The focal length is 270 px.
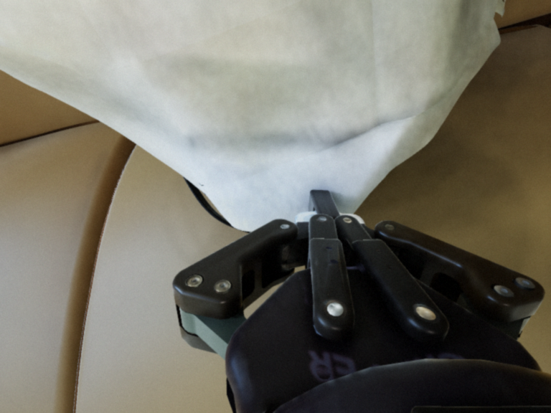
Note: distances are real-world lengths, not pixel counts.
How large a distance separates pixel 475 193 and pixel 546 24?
0.359 meters

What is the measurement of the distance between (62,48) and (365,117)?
0.489 feet

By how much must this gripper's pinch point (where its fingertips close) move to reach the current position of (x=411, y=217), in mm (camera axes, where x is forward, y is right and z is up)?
(55, 88, -12)

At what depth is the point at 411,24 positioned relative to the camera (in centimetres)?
13.7

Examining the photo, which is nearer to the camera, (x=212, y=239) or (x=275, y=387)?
(x=275, y=387)

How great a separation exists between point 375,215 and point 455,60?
0.123 metres

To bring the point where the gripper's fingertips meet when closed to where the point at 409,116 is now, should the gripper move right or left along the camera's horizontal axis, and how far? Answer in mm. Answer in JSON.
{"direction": "right", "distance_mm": 50}

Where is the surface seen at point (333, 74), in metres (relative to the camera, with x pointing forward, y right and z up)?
(0.140, 0.030, 0.069)

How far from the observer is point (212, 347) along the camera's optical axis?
0.085m

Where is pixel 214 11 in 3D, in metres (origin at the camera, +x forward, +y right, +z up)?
(0.113, -0.026, 0.082)

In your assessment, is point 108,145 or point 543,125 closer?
point 543,125

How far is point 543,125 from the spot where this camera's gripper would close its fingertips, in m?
0.231

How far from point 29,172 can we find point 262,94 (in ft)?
1.302

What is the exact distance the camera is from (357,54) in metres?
0.138

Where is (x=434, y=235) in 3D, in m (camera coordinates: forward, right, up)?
(0.220, 0.129, -0.024)

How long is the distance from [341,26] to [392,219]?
0.512 feet

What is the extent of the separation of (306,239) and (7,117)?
0.586m

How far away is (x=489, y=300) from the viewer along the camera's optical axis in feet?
0.284

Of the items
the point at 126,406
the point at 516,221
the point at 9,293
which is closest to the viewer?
the point at 516,221

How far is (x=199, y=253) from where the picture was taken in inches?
10.12

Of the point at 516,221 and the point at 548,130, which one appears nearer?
the point at 516,221

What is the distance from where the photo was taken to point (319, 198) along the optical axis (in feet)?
0.505

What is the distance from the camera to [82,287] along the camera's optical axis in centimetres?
28.8

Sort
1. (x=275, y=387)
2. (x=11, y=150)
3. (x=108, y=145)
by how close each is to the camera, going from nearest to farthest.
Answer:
1. (x=275, y=387)
2. (x=108, y=145)
3. (x=11, y=150)

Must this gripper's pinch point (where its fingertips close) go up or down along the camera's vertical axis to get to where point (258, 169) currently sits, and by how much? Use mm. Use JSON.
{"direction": "up", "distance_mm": 20}

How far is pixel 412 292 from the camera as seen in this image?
0.081 metres

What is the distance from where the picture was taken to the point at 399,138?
0.502ft
